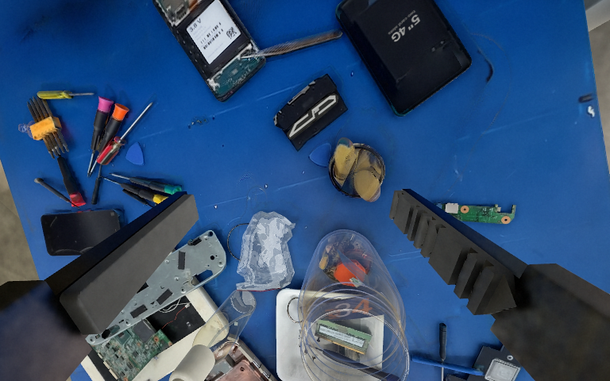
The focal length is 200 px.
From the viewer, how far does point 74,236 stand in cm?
30.7

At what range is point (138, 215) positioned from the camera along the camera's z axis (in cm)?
29.7

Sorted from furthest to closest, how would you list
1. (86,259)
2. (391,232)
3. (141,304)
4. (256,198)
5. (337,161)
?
(141,304) > (256,198) > (391,232) > (337,161) > (86,259)

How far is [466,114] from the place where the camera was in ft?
0.70

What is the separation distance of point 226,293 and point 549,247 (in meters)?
0.39

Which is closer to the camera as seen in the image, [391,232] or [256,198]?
[391,232]

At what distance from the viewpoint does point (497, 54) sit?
0.20m

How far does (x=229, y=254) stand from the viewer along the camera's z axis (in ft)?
0.91

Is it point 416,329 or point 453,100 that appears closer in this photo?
point 453,100

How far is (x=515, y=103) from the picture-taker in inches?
8.12

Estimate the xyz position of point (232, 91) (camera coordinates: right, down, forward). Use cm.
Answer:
(-9.1, -12.4, 24.7)

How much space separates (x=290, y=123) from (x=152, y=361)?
0.41m

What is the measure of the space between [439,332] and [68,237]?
54.5 centimetres

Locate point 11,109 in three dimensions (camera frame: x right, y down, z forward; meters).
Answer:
(-0.474, -0.131, 0.319)

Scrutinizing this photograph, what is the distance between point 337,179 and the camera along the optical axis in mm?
223

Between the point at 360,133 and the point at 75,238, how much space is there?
0.45 m

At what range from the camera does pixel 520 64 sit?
0.20 metres
